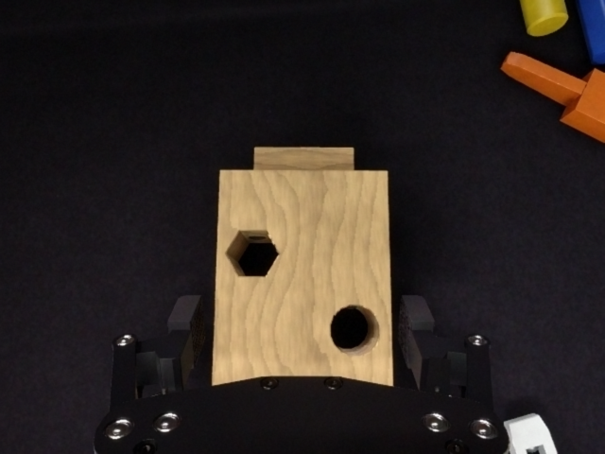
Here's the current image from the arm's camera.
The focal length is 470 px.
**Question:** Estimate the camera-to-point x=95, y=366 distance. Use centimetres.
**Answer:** 18.2cm

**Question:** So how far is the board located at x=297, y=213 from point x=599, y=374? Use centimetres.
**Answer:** 13.2cm

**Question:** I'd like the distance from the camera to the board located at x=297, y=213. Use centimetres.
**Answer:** 16.1cm

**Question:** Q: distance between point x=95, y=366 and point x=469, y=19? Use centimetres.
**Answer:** 21.1cm

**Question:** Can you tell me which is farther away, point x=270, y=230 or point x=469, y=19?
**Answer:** Point x=469, y=19

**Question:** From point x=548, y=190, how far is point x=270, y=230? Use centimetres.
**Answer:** 11.7cm

